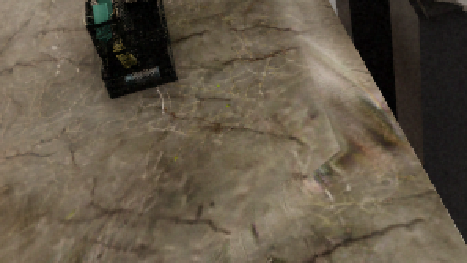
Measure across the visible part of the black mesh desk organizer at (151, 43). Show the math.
Actual span ≈ 11.1 cm
Opposite edges: (94, 44), (166, 23)
Span in the image = √((166 − 94)² + (44 − 23)²) = 75 px
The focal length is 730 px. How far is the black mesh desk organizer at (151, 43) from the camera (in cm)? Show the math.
Distance from the camera = focal length × actual span ÷ span in the image = 730 × 11.1 ÷ 75 = 108.0 cm
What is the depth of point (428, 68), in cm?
109.9
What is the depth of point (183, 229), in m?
0.870
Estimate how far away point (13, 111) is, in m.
1.092
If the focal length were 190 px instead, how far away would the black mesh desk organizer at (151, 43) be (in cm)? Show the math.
Distance from the camera = focal length × actual span ÷ span in the image = 190 × 11.1 ÷ 75 = 28.1 cm
